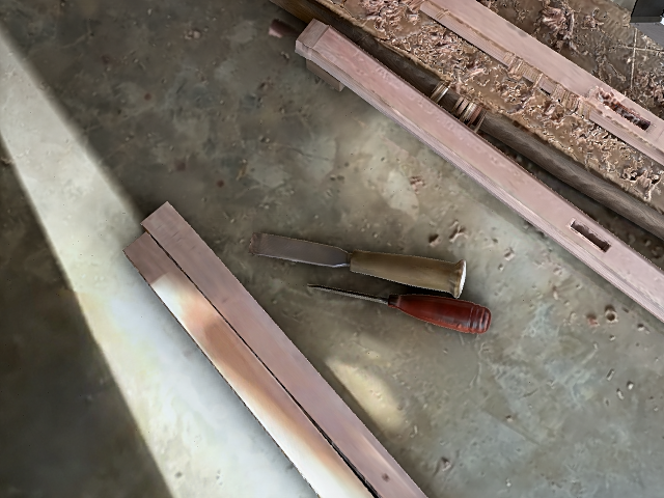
What is the distance between the camera and the large wooden block seen at column 647, row 221 in cm? Tell me briefly. Looks like 257 cm.
Can you tell how far the light wooden board seen at column 193, row 312 is from the camera in cm? Answer in a sentence. The camera is 257 cm from the light wooden board seen at column 193, row 312.
In this photo, does the long light wooden beam seen at column 559, row 226 lie less than 200 cm from the point the shot was taken from? (Y/N) N
What distance separates the point at column 647, row 267 from the camera in cm? Tell me briefly. Looks like 253 cm.
Camera distance of the chisel seen at column 377, row 267 in cm? Answer in a sentence. That's 258 cm.
Judging from the image, how far is the large wooden block seen at column 647, row 221 from the long light wooden beam seen at column 559, row 226 in cm? Tell me briefly. Looks like 10 cm.
400 cm — is the point at column 365, row 81 closer than that to the camera? (Y/N) Y
